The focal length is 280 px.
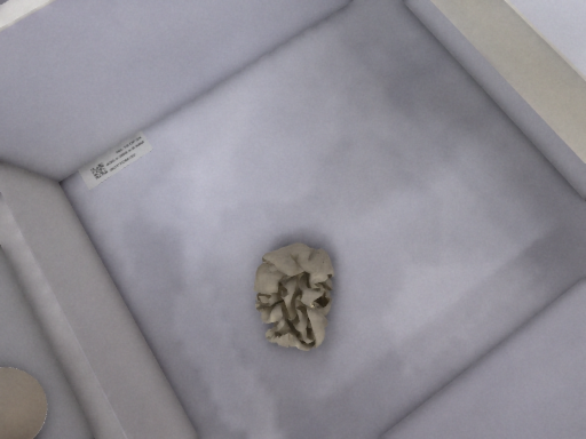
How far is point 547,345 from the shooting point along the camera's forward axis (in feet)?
0.704

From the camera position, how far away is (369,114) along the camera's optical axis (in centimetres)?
29.1

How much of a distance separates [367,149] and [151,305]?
0.256 m

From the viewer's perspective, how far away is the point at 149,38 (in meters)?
0.218

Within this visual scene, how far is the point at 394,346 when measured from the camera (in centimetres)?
25.1

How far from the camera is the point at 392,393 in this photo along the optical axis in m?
0.244

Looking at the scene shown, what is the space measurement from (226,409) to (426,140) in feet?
1.027

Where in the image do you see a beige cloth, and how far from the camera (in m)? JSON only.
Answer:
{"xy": [302, 303], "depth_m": 0.233}

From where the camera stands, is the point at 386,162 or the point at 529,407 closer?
the point at 529,407

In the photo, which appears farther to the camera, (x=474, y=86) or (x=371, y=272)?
(x=474, y=86)

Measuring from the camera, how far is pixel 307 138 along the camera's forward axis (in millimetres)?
288

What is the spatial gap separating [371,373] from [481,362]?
94 mm

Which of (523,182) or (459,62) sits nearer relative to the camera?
(523,182)

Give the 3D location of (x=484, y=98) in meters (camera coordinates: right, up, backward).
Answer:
(0.197, 0.124, -0.291)

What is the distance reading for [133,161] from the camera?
0.288 m

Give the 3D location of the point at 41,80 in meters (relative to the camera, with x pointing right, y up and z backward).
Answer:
(-0.176, 0.098, -0.199)

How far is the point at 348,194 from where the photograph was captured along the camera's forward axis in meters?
0.276

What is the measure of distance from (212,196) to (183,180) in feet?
0.112
